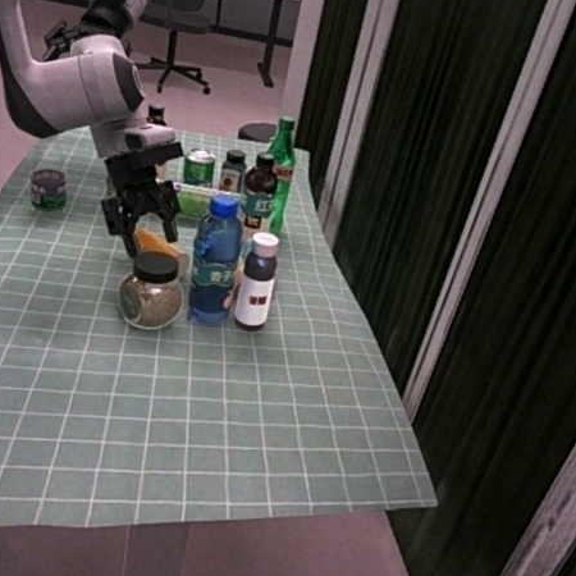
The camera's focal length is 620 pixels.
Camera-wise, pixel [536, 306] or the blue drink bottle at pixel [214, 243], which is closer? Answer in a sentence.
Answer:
Of pixel [536, 306] and the blue drink bottle at pixel [214, 243], nearest the camera position is the blue drink bottle at pixel [214, 243].
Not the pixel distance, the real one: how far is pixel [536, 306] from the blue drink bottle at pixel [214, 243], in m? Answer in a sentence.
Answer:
Between pixel [536, 306] and the blue drink bottle at pixel [214, 243], the distance is 0.58 m.
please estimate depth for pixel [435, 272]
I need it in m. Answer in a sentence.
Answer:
From where the picture was taken, pixel [435, 272] is about 1.39 m away.
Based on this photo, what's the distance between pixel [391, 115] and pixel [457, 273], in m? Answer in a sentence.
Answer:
The straight-line distance between pixel [391, 115] and pixel [457, 273] is 0.48 m.
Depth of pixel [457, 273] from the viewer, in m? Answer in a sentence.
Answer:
The depth of pixel [457, 273] is 1.29 m.
